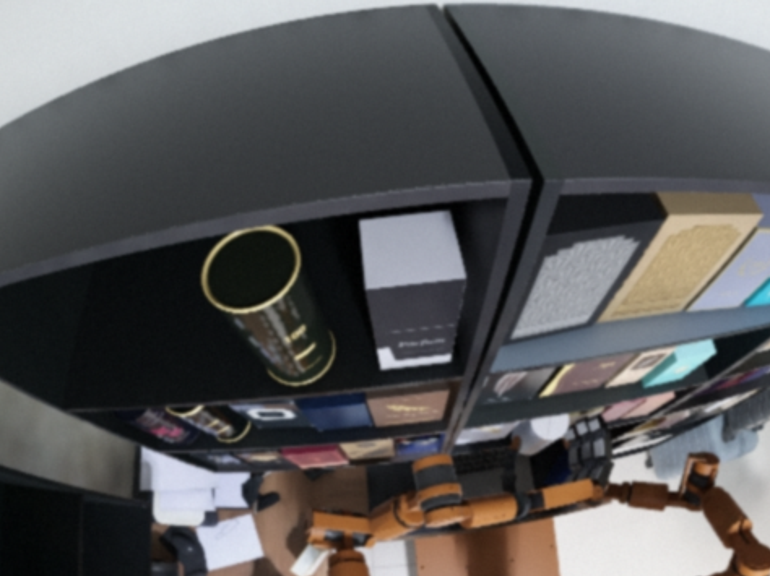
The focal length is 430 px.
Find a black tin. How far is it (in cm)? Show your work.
Position in the image: (291, 328)
Opposite edges: (230, 323), (313, 290)
Size in pixels = sqrt((313 - 230)**2 + (323 - 290)**2) = 89 px
Real size ~ 8.0 cm
Distance from the camera = focal length * real size / size in pixels = 430 * 8.0 / 89 = 38.7 cm
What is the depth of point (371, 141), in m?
0.23
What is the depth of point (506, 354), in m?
0.47
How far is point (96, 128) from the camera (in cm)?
29.3
